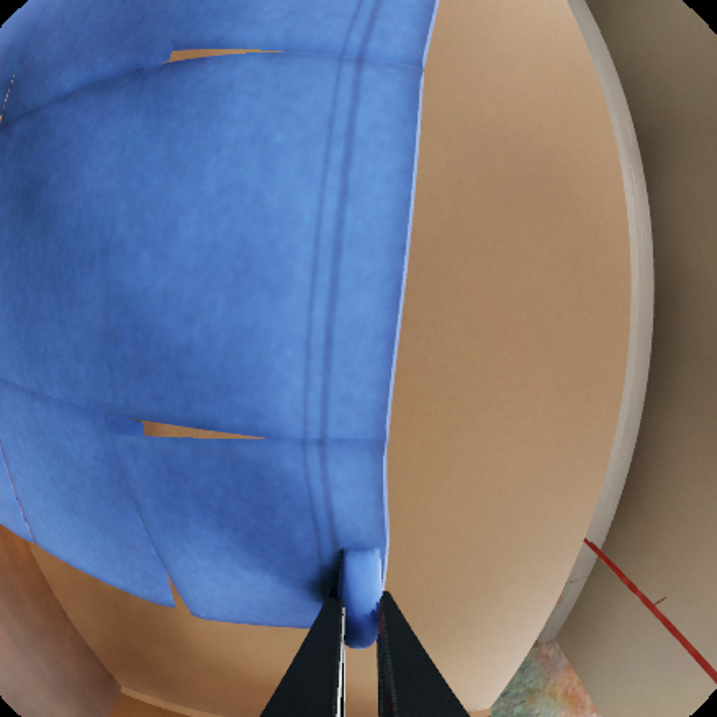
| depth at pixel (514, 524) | 29.7 cm |
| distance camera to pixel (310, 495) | 7.7 cm |
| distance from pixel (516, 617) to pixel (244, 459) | 48.0 cm |
